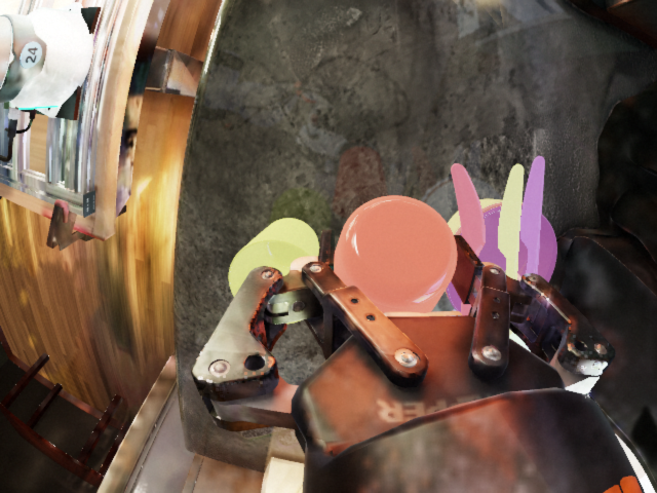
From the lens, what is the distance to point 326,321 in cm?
10.4

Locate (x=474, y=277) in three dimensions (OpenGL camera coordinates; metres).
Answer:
(0.068, -0.014, -0.130)

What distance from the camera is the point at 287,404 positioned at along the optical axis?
74 mm

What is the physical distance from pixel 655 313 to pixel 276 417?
351 mm

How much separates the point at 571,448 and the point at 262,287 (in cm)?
10.2

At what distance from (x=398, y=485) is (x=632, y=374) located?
1.104ft

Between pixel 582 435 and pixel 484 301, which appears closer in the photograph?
pixel 582 435

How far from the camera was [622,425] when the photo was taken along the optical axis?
161 millimetres

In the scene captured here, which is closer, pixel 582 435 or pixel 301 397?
pixel 582 435

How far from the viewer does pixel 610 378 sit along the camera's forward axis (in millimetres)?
195

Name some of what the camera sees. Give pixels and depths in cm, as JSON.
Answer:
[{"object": "yellow-green knife", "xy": [514, 182], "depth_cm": 20.8}, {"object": "red knife", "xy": [468, 193], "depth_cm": 21.4}, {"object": "purple knife", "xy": [530, 233], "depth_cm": 22.3}]

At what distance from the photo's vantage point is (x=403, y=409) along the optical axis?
0.216 feet

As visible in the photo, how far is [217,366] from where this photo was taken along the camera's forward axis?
73 millimetres

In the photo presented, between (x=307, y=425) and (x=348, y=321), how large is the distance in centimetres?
3.4

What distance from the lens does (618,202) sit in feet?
0.828

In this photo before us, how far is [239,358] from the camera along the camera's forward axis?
0.077m

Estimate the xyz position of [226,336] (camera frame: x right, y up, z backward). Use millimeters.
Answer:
(-30, -27, -85)
